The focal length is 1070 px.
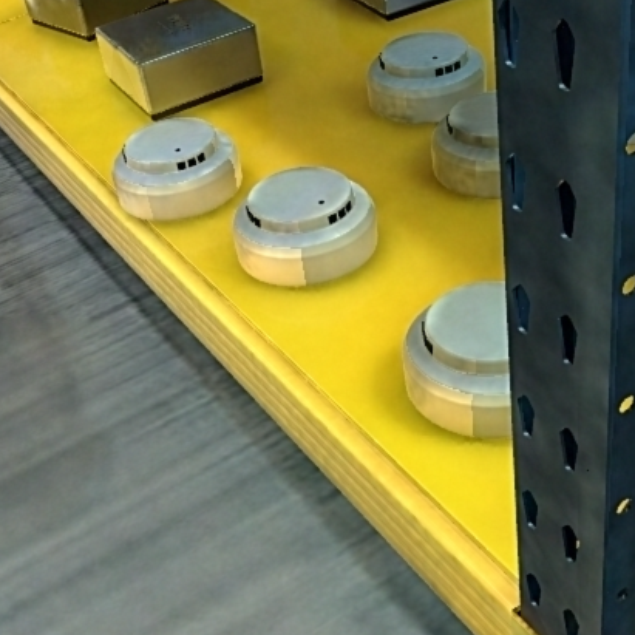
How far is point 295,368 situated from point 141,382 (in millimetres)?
399

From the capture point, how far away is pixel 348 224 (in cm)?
68.8

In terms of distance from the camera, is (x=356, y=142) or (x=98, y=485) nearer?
(x=356, y=142)

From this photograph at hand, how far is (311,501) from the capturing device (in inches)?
33.63

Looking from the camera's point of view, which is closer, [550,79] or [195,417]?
[550,79]

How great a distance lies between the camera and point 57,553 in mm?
846

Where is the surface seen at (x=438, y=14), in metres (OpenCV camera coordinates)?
(0.115, -0.289, 1.021)

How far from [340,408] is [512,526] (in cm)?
12.4

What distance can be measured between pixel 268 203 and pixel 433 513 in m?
0.26

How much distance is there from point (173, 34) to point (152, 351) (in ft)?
0.99

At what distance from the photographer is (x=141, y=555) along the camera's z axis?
83.3cm

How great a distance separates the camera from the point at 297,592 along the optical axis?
786mm

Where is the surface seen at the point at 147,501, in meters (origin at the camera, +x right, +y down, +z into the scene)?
(-0.140, 0.151, 0.878)

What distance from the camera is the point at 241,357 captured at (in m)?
0.68

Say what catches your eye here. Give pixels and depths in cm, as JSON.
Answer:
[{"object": "grey metallic block", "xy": [166, 51], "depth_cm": 89.3}]

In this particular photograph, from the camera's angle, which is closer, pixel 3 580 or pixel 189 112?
pixel 3 580

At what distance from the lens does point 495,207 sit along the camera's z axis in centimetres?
74.2

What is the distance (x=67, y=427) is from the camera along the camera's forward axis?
964 millimetres
